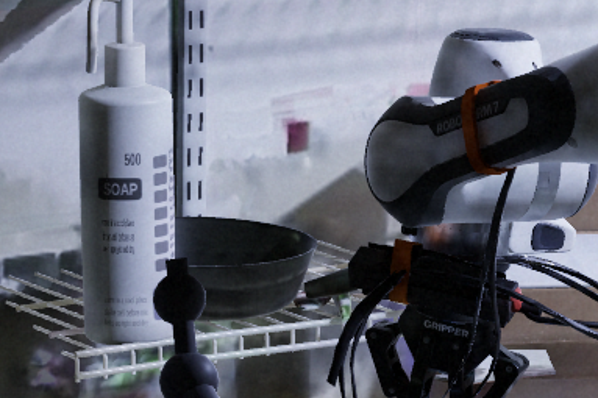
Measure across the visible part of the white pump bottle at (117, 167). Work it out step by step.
Physical size ≈ 7.9 cm
Edges: (79, 168), (173, 166)
Apparent size = sqrt((173 - 79)^2 + (168 - 166)^2) = 94 px
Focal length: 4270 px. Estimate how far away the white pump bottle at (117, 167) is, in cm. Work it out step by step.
Depth = focal length * physical size / apparent size = 4270 * 7.9 / 94 = 358.9 cm
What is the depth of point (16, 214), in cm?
390.8
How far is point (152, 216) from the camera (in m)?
3.600
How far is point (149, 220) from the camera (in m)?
3.599
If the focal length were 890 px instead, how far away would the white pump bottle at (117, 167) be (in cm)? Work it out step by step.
Depth = focal length * physical size / apparent size = 890 * 7.9 / 94 = 74.8 cm
